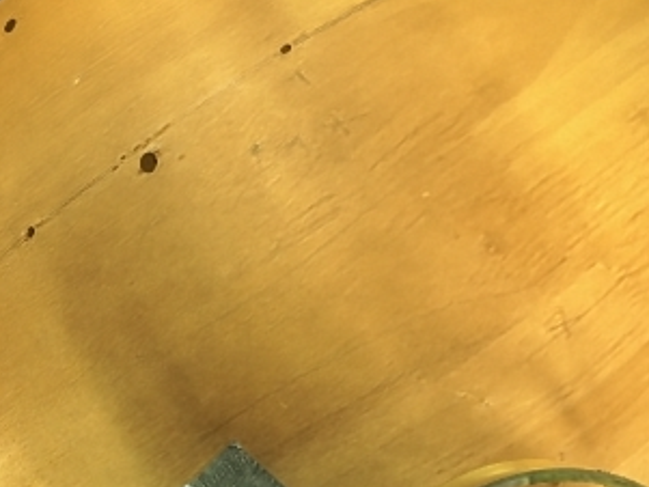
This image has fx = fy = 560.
Input: From this vantage point, how far off is the spot at pixel (x=540, y=218) (millimetres)?
Output: 213
Input: Please tell me the depth of the spot at pixel (x=490, y=26) as seen from the camera. In millimetres, please.
Output: 227
Input: Next, the distance between the spot at pixel (x=531, y=257) and the spot at pixel (x=324, y=442). In millimetres, please.
Output: 111
